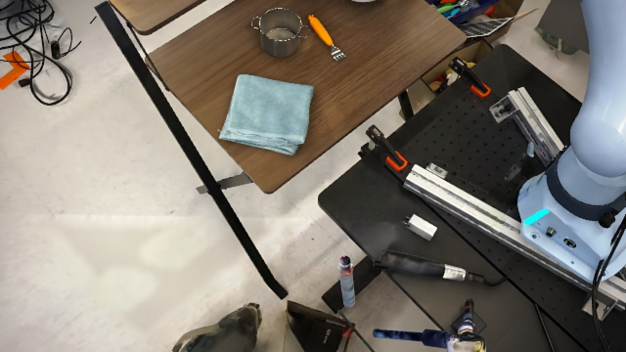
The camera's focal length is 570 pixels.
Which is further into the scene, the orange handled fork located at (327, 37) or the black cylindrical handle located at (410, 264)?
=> the orange handled fork
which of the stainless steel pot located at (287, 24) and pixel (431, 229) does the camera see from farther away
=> the stainless steel pot located at (287, 24)
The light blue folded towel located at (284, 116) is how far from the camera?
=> 123.4 cm
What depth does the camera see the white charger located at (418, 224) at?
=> 109.8 cm
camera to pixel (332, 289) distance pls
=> 174.3 cm
